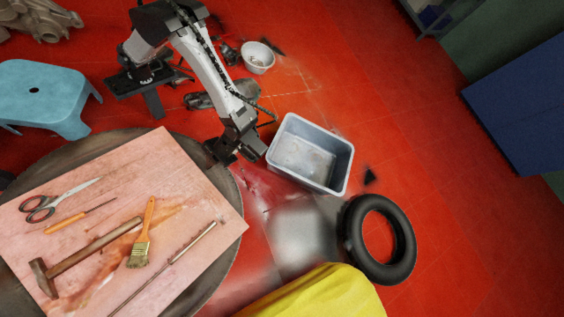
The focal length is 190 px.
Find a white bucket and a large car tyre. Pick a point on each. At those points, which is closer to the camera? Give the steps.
White bucket: at (267, 59), depth ≈ 117.6 cm
Large car tyre: at (60, 158), depth ≈ 52.8 cm
Comparison: 52.8 < 117.6
Closer: large car tyre
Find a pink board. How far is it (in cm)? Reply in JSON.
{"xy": [173, 214], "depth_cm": 55.7}
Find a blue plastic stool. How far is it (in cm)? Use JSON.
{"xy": [53, 82], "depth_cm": 67.3}
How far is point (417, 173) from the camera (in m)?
1.288
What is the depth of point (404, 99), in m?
1.575
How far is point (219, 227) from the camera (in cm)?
58.5
